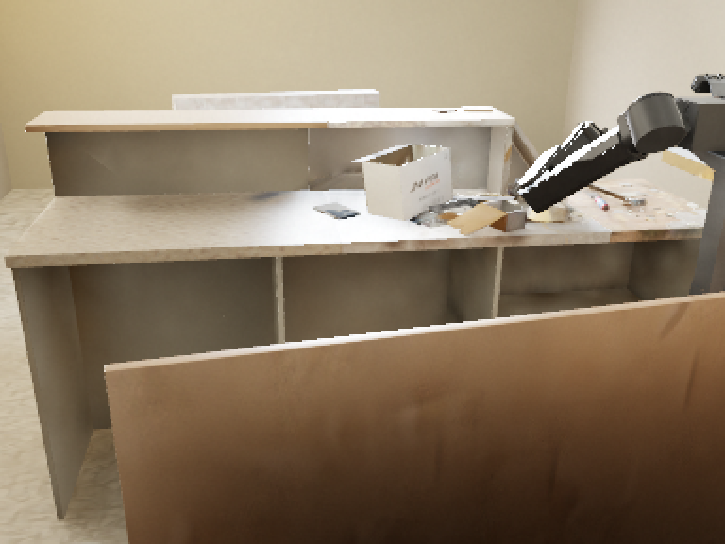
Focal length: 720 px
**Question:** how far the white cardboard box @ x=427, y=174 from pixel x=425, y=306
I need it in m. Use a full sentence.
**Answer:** distance from the white cardboard box @ x=427, y=174 to pixel x=425, y=306 is roughly 0.75 m

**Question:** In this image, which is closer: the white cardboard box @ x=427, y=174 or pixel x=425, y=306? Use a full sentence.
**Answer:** Of the white cardboard box @ x=427, y=174 and pixel x=425, y=306, the camera is closer to the white cardboard box @ x=427, y=174.

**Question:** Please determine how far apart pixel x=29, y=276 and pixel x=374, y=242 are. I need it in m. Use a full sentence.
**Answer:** Pixel x=29, y=276 and pixel x=374, y=242 are 1.03 m apart.

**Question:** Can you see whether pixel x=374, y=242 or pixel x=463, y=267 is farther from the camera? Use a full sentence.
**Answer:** Comparing pixel x=463, y=267 and pixel x=374, y=242, the more distant object is pixel x=463, y=267.

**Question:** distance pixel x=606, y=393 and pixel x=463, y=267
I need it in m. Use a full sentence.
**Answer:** Pixel x=606, y=393 and pixel x=463, y=267 are 1.56 m apart.

